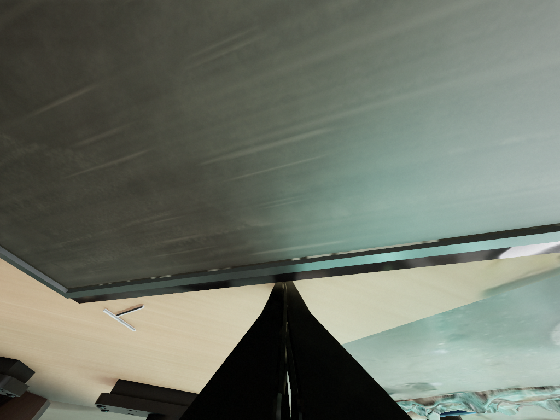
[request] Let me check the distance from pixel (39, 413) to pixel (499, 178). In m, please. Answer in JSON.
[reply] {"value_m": 0.850}
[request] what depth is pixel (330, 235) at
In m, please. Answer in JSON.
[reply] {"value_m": 0.062}
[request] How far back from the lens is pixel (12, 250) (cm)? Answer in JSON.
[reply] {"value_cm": 7.9}
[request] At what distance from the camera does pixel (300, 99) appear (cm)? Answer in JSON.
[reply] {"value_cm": 4.0}
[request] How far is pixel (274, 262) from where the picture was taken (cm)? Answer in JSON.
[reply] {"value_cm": 7.1}
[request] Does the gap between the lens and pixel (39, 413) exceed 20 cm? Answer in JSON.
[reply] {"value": true}
